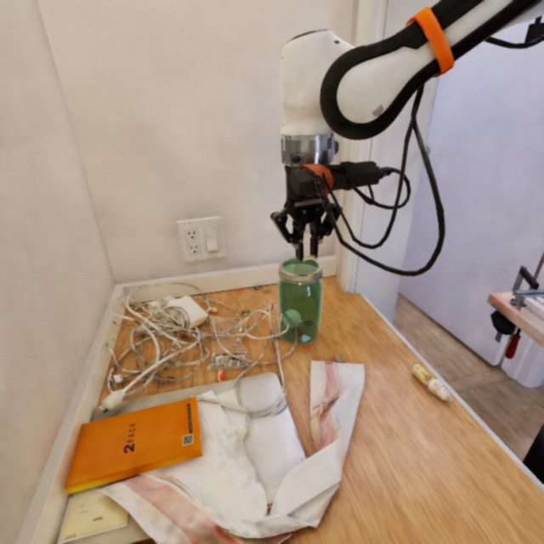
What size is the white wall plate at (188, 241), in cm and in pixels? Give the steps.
Actual size ≈ 11.0 cm
Edge pixels: (179, 241), (223, 235)
Size in pixels = √((223 − 179)² + (241 − 235)²) = 44 px
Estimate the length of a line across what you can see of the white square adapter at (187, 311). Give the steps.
Actual size ≈ 7.8 cm
Edge pixels: (175, 299), (200, 323)
Size in pixels = √((200 − 175)² + (323 − 299)²) = 35 px
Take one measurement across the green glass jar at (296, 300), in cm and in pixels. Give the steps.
Actual size ≈ 9.0 cm
Edge pixels: (277, 300), (322, 300)
Size in pixels = 322 − 277 = 45 px
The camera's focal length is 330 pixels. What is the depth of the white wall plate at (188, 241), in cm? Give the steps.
Distance from the camera = focal length × actual size / size in pixels = 330 × 11.0 / 44 = 82.5 cm
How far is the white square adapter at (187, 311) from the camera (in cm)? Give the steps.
Distance from the camera = focal length × actual size / size in pixels = 330 × 7.8 / 35 = 73.5 cm
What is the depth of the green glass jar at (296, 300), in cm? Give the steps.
Distance from the camera = focal length × actual size / size in pixels = 330 × 9.0 / 45 = 66.0 cm
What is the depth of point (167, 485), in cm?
39.7
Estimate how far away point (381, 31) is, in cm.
60.6
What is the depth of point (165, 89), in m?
0.670
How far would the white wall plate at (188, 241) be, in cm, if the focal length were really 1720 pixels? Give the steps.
Distance from the camera = focal length × actual size / size in pixels = 1720 × 11.0 / 44 = 430.0 cm
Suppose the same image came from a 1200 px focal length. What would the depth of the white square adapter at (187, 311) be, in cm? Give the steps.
Distance from the camera = focal length × actual size / size in pixels = 1200 × 7.8 / 35 = 267.4 cm
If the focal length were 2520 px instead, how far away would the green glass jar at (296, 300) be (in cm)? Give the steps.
Distance from the camera = focal length × actual size / size in pixels = 2520 × 9.0 / 45 = 504.0 cm
